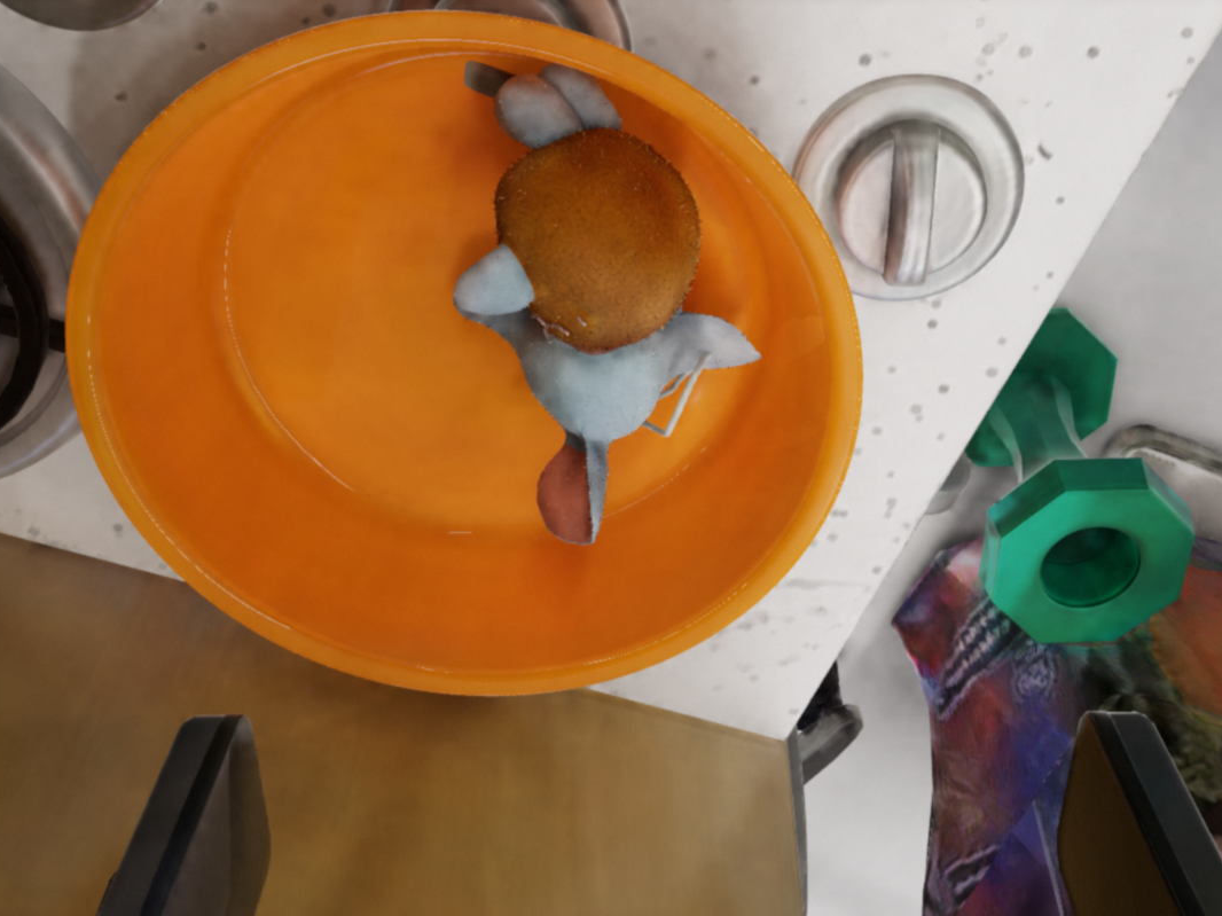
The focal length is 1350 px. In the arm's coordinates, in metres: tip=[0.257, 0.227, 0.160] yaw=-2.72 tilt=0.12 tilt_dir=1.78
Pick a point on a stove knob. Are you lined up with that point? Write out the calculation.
Stove knob: at (907, 214)
Going straight down, the gripper lands at: (664, 225)
Gap right in the image ≈ 0.052 m
Gap up in the image ≈ -0.014 m
Image right, in the arm's axes = (cos(yaw), sin(yaw)) = (cos(-2.72), sin(-2.72)) = (-0.912, -0.409)
Image up, in the arm's axes = (-sin(yaw), cos(yaw)) = (0.409, -0.912)
Move = gap right · image right + gap up · image up = 0.052 · (-0.912, -0.409) + (-0.014) · (0.409, -0.912) = (-0.053, -0.008) m
New position = tip + move = (0.257, 0.227) + (-0.053, -0.008) = (0.204, 0.219) m
Length of the move = √((-0.053)² + (-0.008)²) = 0.054 m
Lined up (within 0.02 m)? 0.054 ≥ 0.02, so no
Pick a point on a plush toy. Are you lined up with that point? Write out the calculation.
Plush toy: at (569, 267)
Going straight down, the gripper lands at: (664, 225)
Gap right in the image ≈ -0.018 m
Gap up in the image ≈ -0.005 m
Image right, in the arm's axes = (cos(yaw), sin(yaw)) = (cos(-2.72), sin(-2.72)) = (-0.912, -0.409)
Image up, in the arm's axes = (-sin(yaw), cos(yaw)) = (0.409, -0.912)
Move = gap right · image right + gap up · image up = -0.018 · (-0.912, -0.409) + (-0.005) · (0.409, -0.912) = (0.014, 0.012) m
New position = tip + move = (0.257, 0.227) + (0.014, 0.012) = (0.271, 0.239) m
Length of the move = √(0.014² + 0.012²) = 0.018 m
Lined up (within 0.02 m)? 0.018 < 0.02, so yes
